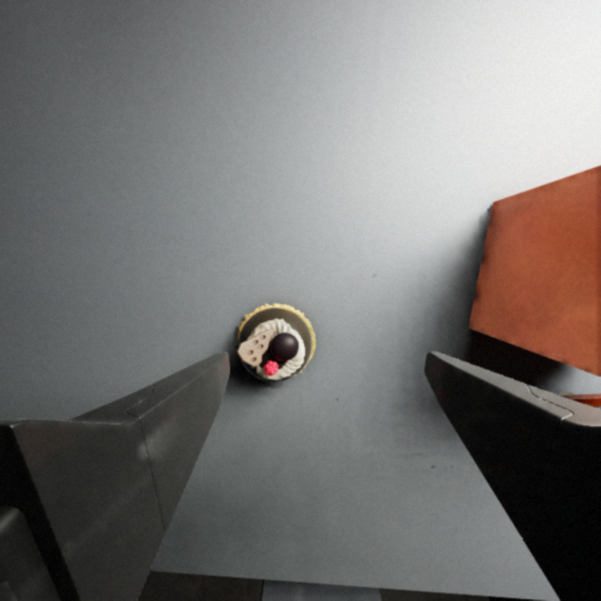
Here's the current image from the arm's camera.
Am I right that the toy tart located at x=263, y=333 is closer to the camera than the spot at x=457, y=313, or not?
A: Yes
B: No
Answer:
A
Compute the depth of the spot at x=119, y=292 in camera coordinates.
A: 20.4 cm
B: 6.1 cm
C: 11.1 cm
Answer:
A
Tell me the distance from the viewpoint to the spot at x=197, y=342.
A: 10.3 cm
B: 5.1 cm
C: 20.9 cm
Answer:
C
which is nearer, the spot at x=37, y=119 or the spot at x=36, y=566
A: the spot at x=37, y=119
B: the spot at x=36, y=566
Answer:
B
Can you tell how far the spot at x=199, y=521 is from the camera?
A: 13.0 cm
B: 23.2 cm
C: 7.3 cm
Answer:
B
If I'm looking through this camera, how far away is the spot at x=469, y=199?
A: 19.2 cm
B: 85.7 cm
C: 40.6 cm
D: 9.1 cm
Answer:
A
